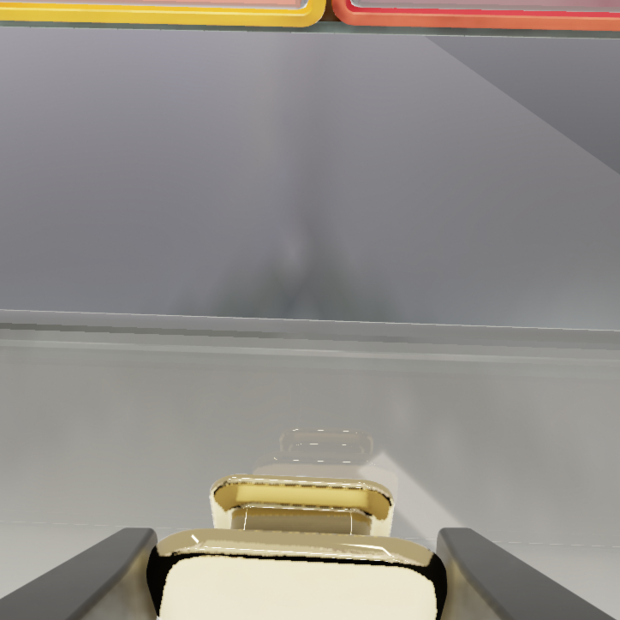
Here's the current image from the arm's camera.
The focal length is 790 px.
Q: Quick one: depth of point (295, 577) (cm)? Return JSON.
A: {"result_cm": 8.8}
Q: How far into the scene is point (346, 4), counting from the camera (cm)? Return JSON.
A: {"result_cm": 12.0}
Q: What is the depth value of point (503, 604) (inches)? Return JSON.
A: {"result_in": 2.9}
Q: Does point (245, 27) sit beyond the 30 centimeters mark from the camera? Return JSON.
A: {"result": false}
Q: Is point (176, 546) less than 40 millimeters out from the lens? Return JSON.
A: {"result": false}
